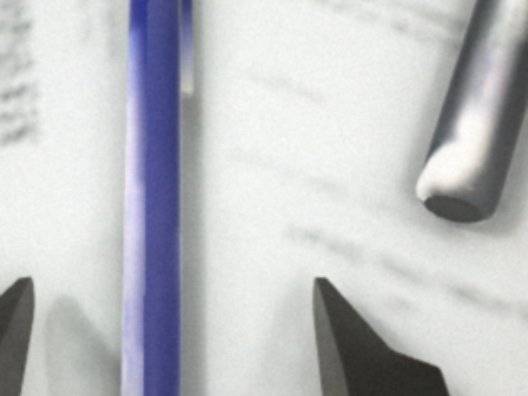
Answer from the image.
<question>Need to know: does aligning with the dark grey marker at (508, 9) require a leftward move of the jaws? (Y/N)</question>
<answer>N</answer>
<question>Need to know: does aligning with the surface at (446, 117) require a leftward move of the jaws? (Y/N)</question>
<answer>N</answer>
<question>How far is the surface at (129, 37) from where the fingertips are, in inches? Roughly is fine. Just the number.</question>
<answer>2</answer>
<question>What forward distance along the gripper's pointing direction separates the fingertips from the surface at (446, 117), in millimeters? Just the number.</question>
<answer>18</answer>
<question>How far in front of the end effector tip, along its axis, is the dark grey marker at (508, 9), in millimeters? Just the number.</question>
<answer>31</answer>
